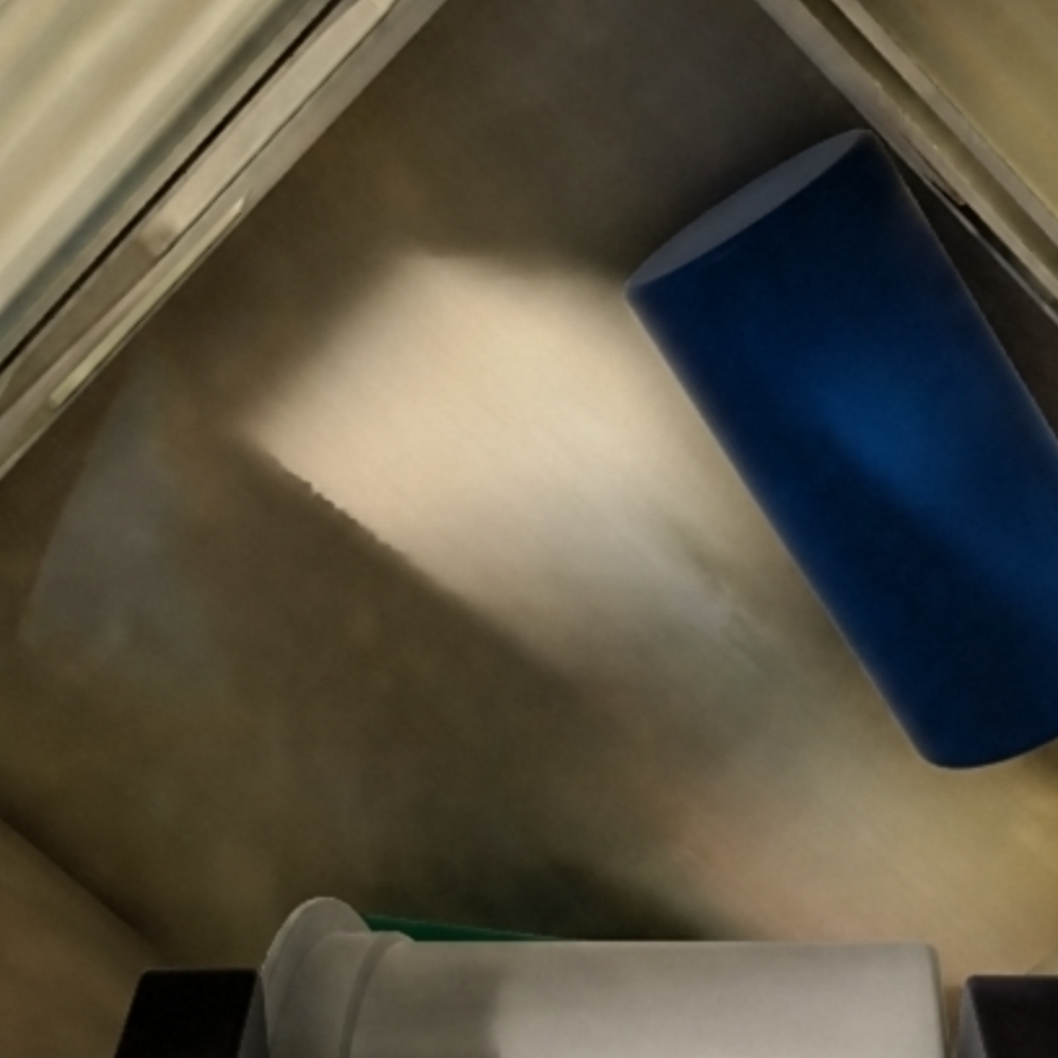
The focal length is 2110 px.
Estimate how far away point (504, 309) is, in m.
0.219
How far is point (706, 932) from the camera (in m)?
0.244
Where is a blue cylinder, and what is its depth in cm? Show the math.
Position in the image: (890, 379)
Edge pixels: (780, 540), (1024, 383)
Apparent span = √((1024 - 780)² + (540 - 383)²) = 290 px
True span ≈ 2.8 cm
Depth = focal length · true span / apparent span = 2110 · 2.8 / 290 = 20.4 cm
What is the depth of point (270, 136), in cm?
14.1
